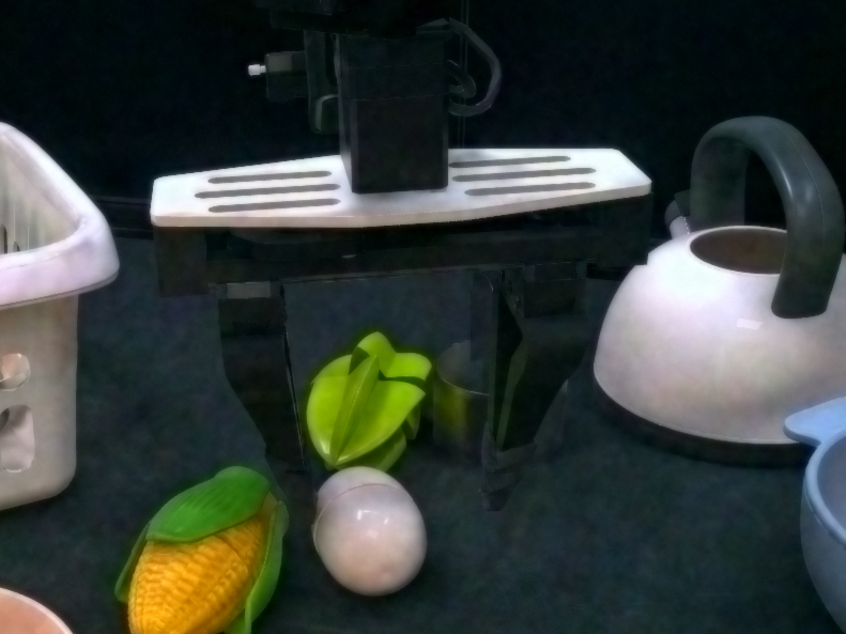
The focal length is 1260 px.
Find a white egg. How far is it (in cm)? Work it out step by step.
Position in the image: (362, 531)
Edge pixels: (354, 488), (389, 593)
Span in pixels = √((389 - 354)² + (593 - 488)²) = 111 px
Physical span ≈ 3.8 cm
Distance = focal length × physical span / span in pixels = 1260 × 3.8 / 111 = 43.1 cm
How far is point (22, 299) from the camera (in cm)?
42.8
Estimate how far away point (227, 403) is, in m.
0.579
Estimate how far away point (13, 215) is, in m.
0.552
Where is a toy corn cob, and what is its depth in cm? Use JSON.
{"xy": [199, 514], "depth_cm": 41.8}
